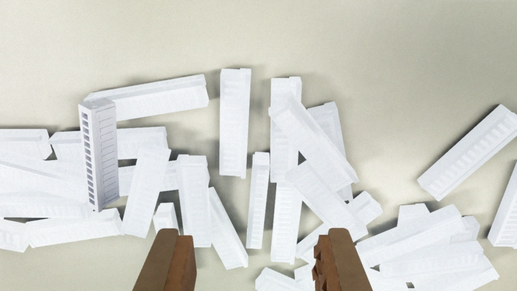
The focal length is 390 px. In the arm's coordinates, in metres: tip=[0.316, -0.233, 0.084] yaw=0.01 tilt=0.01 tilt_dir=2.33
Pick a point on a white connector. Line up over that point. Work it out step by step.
White connector: pixel (95, 145)
Where the gripper would land: (255, 184)
Error right in the picture ≈ -0.039 m
Error up in the picture ≈ 0.016 m
Picture right, in the arm's axes = (cos(yaw), sin(yaw)) = (cos(0.01), sin(0.01)) = (1.000, 0.010)
Picture up, in the arm's axes = (-sin(yaw), cos(yaw)) = (-0.010, 1.000)
Move = error right × picture right + error up × picture up = -0.039 × (1.000, 0.010) + 0.016 × (-0.010, 1.000) = (-0.039, 0.016) m
New position = tip + move = (0.316, -0.233) + (-0.039, 0.016) = (0.277, -0.217) m
Distance to move = √((-0.039)² + 0.016²) = 0.042 m
Lined up before the move (within 0.02 m)? 0.042 ≥ 0.02, so no
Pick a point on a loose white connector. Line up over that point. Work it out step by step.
Loose white connector: pixel (450, 218)
Where the gripper would land: (255, 184)
Error right in the picture ≈ 0.057 m
Error up in the picture ≈ -0.010 m
Picture right, in the arm's axes = (cos(yaw), sin(yaw)) = (cos(0.01), sin(0.01)) = (1.000, 0.010)
Picture up, in the arm's axes = (-sin(yaw), cos(yaw)) = (-0.010, 1.000)
Move = error right × picture right + error up × picture up = 0.057 × (1.000, 0.010) + (-0.010) × (-0.010, 1.000) = (0.057, -0.009) m
New position = tip + move = (0.316, -0.233) + (0.057, -0.009) = (0.373, -0.242) m
Distance to move = √(0.057² + (-0.009)²) = 0.058 m
Lined up before the move (within 0.02 m)? 0.058 ≥ 0.02, so no
